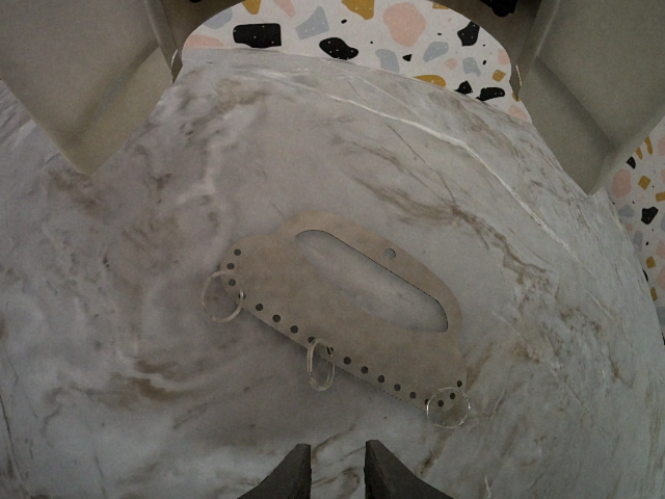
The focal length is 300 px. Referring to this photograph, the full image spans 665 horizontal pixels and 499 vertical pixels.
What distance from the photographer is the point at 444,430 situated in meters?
0.133

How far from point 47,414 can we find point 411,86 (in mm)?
415

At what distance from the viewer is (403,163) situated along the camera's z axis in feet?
0.728

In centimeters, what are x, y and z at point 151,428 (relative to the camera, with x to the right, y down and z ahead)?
(-8.2, 8.1, 9.9)

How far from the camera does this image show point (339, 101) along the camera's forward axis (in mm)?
241

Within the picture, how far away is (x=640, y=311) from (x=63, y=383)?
1.967ft

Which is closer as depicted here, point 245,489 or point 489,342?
point 245,489

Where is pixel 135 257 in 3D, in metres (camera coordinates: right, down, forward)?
(-0.105, 0.004, 0.134)

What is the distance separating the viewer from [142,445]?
0.094m

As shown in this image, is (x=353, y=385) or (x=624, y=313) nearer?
(x=353, y=385)

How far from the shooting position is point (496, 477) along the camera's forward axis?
123 mm

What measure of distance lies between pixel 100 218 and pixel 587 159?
0.643 feet

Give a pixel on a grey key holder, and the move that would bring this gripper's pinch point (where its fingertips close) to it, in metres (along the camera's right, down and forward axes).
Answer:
(276, 264), offset (-0.030, -0.057, 0.075)

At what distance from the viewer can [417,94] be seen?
29.1cm

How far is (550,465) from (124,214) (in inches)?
12.91

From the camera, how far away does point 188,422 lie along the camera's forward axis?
0.107 meters

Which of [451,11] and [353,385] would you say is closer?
[353,385]

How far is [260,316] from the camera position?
13.7 centimetres
